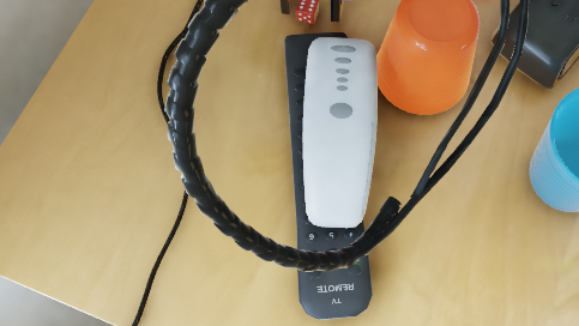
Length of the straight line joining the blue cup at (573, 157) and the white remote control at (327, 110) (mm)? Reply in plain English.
It's about 196mm.
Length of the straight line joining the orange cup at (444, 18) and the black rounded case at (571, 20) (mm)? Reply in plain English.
It's about 116mm.
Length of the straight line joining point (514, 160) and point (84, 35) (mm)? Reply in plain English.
It's about 352mm.
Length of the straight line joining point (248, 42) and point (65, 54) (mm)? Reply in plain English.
It's about 143mm.
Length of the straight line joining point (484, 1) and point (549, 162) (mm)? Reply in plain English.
It's about 180mm.
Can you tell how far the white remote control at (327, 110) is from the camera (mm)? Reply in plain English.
It's roughly 440mm from the lens.
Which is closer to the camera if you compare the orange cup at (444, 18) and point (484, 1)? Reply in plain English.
Pretty sure it's the orange cup at (444, 18).
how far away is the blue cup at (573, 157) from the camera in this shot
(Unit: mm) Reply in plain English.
It's 479mm away.
